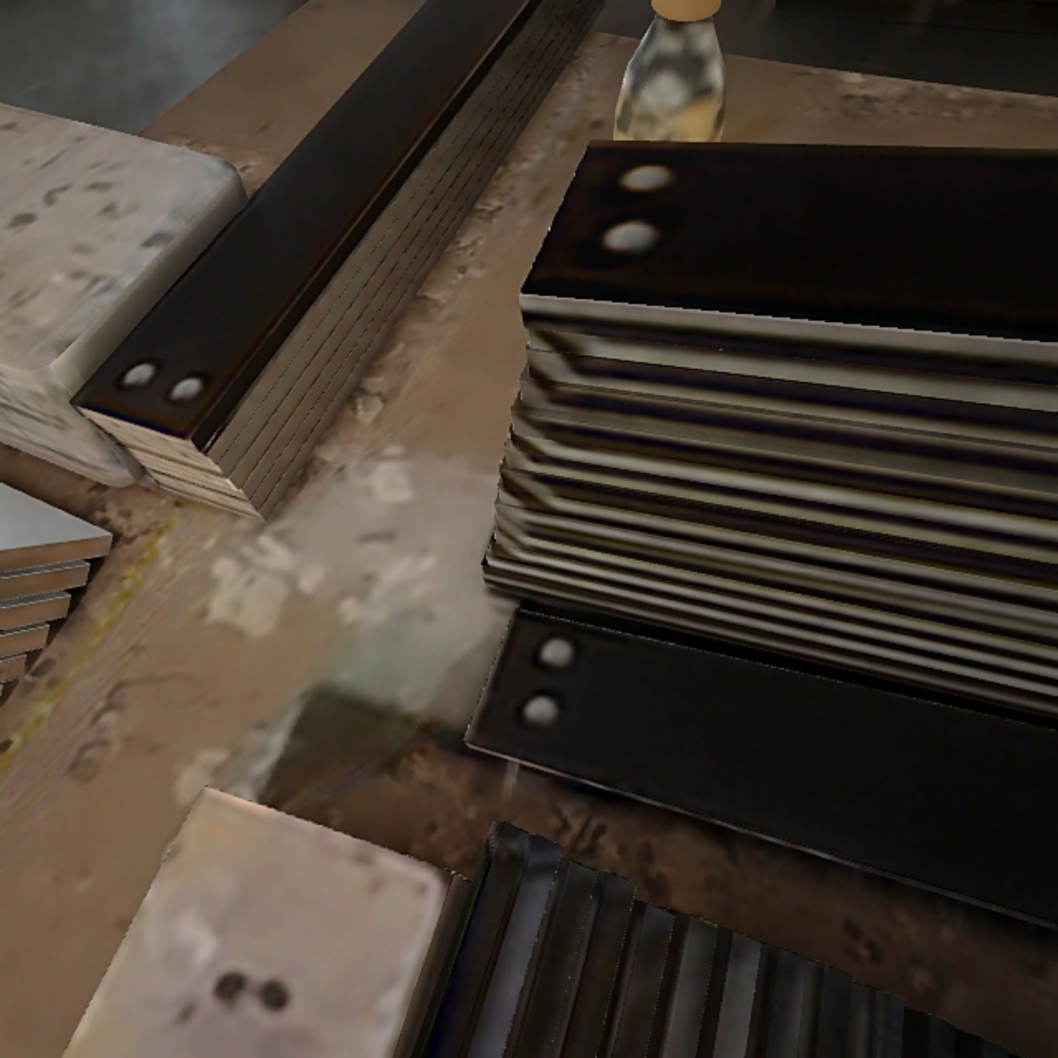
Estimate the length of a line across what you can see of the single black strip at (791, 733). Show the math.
Actual size ≈ 7.6 cm
Endpoints: (759, 837), (810, 674)
Size in pixels = √((810 - 759)² + (837 - 674)²) = 171 px
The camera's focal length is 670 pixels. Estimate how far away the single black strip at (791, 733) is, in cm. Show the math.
Distance = focal length · actual size / size in pixels = 670 · 7.6 / 171 = 29.8 cm
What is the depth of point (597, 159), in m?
0.221
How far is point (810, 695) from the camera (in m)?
0.306
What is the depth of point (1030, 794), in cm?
27.1
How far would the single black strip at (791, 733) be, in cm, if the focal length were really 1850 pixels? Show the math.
Distance = focal length · actual size / size in pixels = 1850 · 7.6 / 171 = 82.2 cm
